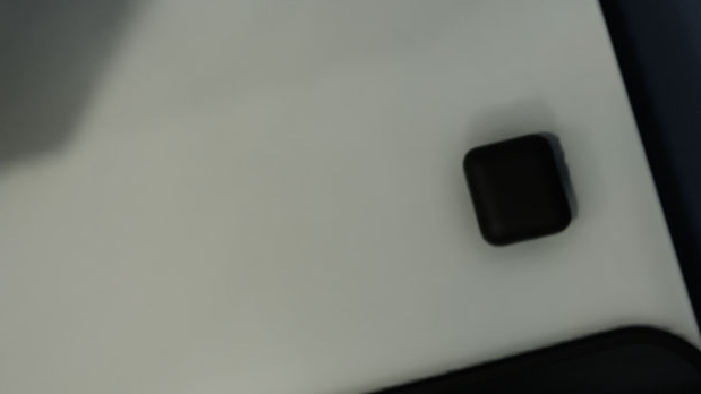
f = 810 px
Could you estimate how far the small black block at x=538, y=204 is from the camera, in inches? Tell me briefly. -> About 6.7 inches.
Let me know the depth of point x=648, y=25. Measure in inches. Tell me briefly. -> Point x=648, y=25 sits about 9.4 inches away.
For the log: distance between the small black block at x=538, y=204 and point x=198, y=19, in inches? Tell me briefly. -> About 3.7 inches, straight-line.
